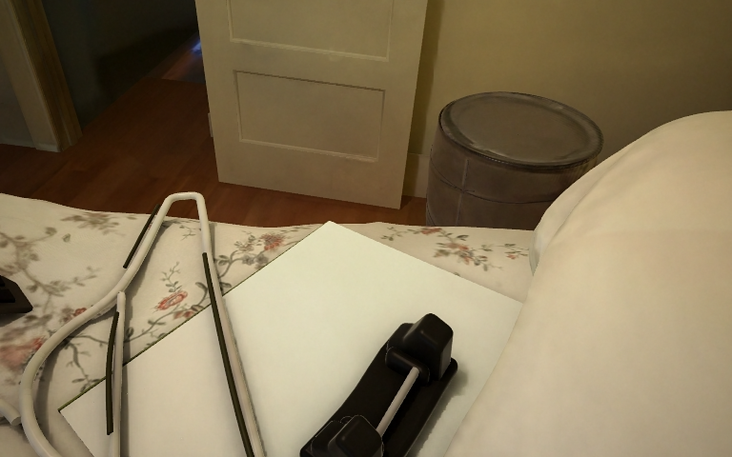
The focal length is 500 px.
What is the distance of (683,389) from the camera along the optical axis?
0.200 meters

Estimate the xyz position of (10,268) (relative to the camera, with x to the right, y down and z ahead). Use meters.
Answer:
(-0.305, 0.035, 0.434)

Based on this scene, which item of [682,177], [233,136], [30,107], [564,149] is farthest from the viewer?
[30,107]

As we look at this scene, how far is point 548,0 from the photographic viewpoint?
4.917 ft

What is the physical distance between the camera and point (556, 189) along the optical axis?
127.2 cm

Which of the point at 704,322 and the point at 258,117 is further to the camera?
the point at 258,117

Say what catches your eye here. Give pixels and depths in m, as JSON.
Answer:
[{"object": "white hangers", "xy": [239, 400], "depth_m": 0.348}]

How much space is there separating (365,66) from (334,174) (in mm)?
422

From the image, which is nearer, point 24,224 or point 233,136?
point 24,224

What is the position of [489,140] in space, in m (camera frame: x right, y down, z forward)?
(0.335, -0.239, 1.369)

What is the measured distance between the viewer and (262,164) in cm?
185.6

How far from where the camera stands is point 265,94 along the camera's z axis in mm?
1696

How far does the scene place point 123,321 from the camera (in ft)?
1.293

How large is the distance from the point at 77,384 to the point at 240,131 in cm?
152.0

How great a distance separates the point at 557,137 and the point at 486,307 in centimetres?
108.7

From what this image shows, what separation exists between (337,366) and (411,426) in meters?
0.076

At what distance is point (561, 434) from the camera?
233 mm

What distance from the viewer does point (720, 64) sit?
1.546 m
